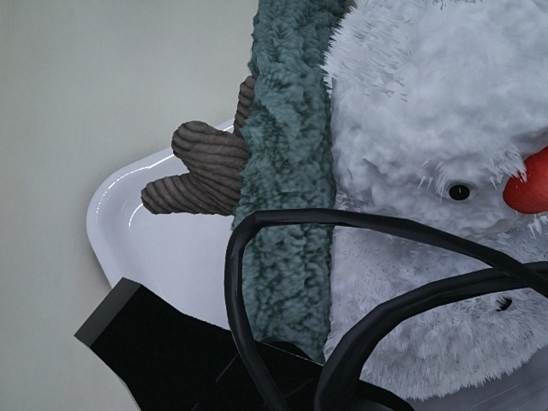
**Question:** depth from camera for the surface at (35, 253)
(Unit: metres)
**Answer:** 0.455 m.

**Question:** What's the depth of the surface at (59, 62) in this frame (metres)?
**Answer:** 0.509 m.

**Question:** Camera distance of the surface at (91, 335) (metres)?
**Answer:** 0.229 m.

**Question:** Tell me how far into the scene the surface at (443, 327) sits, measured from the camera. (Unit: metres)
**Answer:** 0.341 m.

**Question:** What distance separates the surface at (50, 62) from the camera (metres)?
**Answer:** 0.510 m.

